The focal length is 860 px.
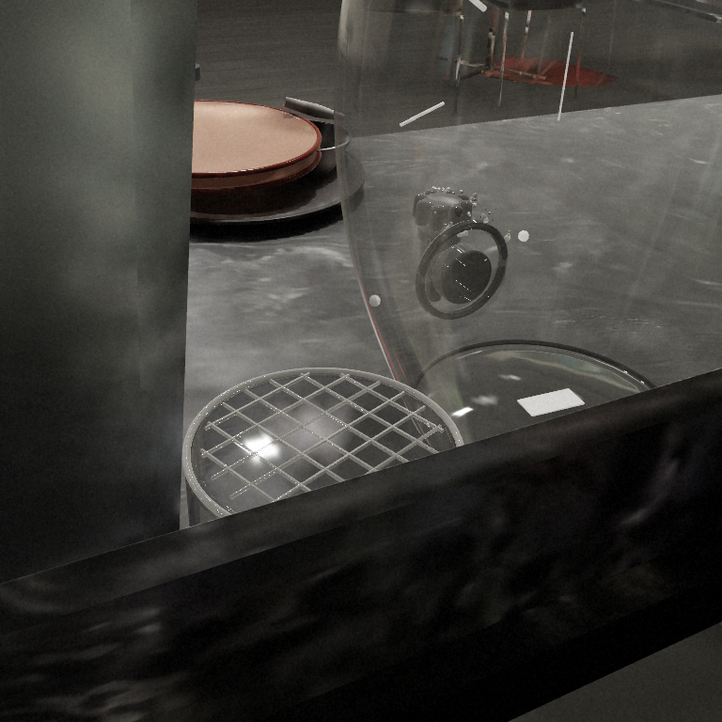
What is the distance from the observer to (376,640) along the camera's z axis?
32.2 centimetres

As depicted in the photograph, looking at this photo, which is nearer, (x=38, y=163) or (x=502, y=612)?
(x=38, y=163)

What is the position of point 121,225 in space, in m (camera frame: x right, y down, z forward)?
(-0.062, -0.035, 0.222)

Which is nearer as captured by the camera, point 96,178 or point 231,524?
point 96,178

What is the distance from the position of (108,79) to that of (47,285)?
6.2cm

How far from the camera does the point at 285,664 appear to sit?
303 mm

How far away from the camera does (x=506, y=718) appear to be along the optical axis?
0.355 m

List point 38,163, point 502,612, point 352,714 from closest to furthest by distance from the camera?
point 38,163 → point 352,714 → point 502,612

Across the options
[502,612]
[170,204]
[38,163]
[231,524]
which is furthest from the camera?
[502,612]

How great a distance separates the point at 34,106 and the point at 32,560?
0.191 metres

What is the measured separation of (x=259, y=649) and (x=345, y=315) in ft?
1.000

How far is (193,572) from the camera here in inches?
9.20

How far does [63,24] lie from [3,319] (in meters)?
0.085

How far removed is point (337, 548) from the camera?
285mm

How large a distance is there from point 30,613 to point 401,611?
14.4cm

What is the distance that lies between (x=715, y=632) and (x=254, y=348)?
0.690 m

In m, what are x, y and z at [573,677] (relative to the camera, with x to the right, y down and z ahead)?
(0.090, 0.134, 0.365)

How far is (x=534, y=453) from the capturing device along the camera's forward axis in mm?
284

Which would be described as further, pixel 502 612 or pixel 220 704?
pixel 502 612

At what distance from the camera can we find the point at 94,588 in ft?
0.746

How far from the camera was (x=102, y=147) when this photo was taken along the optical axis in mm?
203

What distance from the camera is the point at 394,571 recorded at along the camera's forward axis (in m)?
0.305

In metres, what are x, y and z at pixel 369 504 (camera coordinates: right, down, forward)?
(0.003, 0.043, 0.260)
